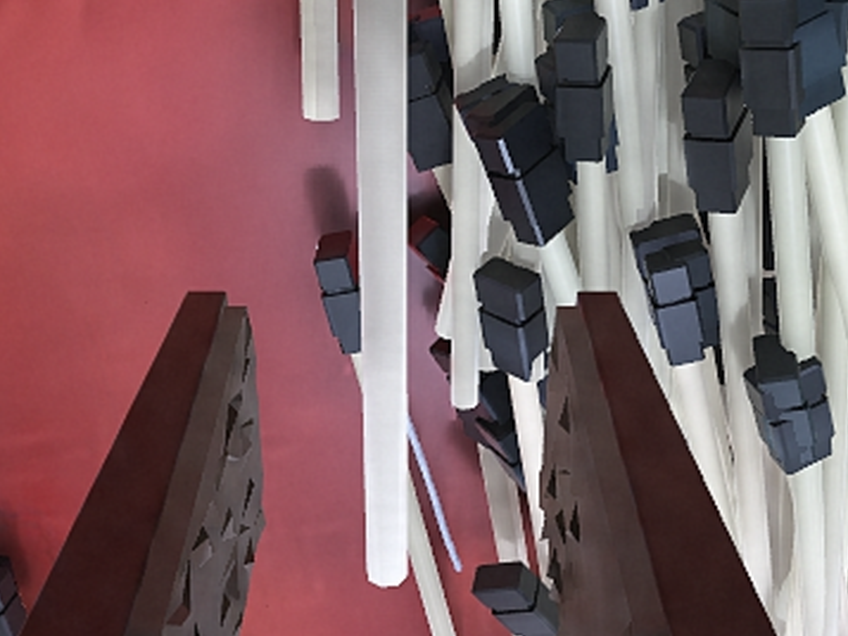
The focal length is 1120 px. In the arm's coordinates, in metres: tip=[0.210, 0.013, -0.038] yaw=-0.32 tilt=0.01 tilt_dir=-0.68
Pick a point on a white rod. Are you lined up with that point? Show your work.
White rod: at (376, 70)
Where the gripper would land: (402, 313)
Offset right in the picture: about -0.002 m
Offset up in the picture: about 0.028 m
Picture right, in the arm's axes = (cos(yaw), sin(yaw)) = (cos(-0.32), sin(-0.32)) = (0.949, -0.315)
Picture up, in the arm's axes = (-sin(yaw), cos(yaw)) = (0.315, 0.949)
Move = offset right * picture right + offset up * picture up = -0.002 * (0.949, -0.315) + 0.028 * (0.315, 0.949) = (0.007, 0.027) m
Target = tip + move = (0.210, 0.013) + (0.007, 0.027) = (0.217, 0.040) m
Length of the move = sqrt(0.007^2 + 0.027^2) = 0.028 m
Lined up (within 0.02 m)? 0.028 >= 0.02, so no
